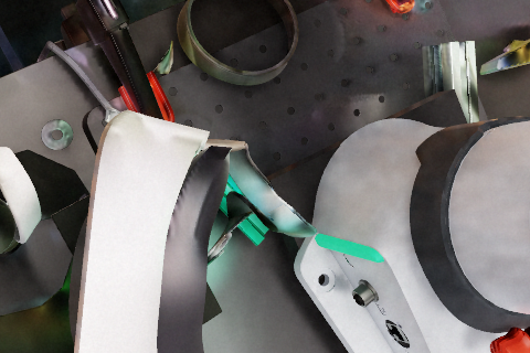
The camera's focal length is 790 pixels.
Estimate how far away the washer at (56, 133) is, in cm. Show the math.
True size ≈ 2.1 cm
Edges: (56, 119), (56, 150)
Size in the image = 150 − 119 = 31 px
Distance from the camera = focal length × true size ÷ size in the image = 790 × 2.1 ÷ 31 = 53.5 cm
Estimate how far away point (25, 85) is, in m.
0.528
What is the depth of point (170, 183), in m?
0.360
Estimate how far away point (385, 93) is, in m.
0.638
